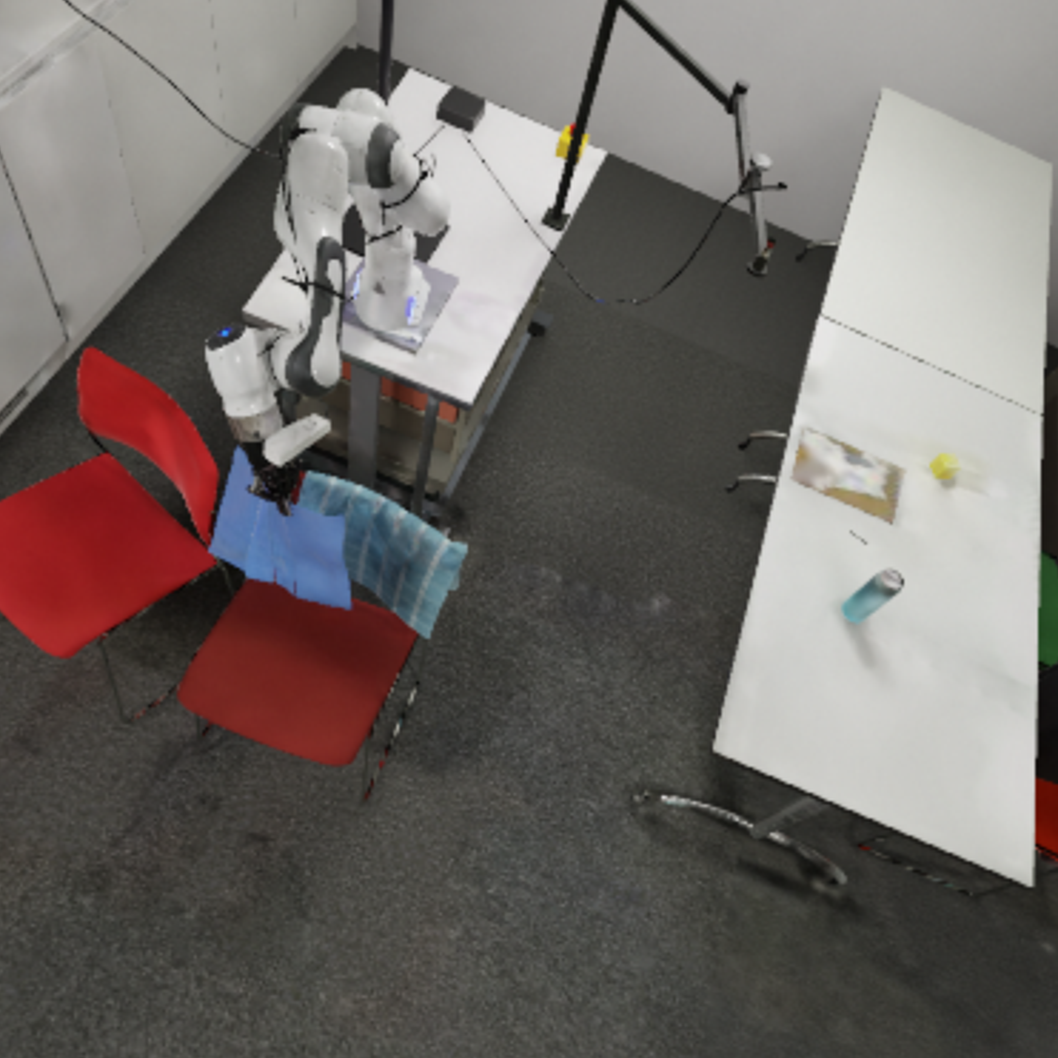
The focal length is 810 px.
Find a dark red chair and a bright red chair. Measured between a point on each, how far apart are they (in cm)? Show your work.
Dark red chair: pixel (300, 677), depth ≈ 189.2 cm
Bright red chair: pixel (121, 563), depth ≈ 193.7 cm
Difference across the image ≈ 51.9 cm
Depth difference = 193.7 − 189.2 = 4.5 cm
Distance = √(difference across the image² + depth difference²) = √(51.9² + 4.5²) = 52.1 cm
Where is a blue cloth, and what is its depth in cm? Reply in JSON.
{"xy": [266, 543], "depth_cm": 167.9}
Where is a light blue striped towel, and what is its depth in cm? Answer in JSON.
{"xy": [423, 566], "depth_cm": 180.3}
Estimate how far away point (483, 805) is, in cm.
230.5
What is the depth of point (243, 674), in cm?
185.3
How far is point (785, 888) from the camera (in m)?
2.393
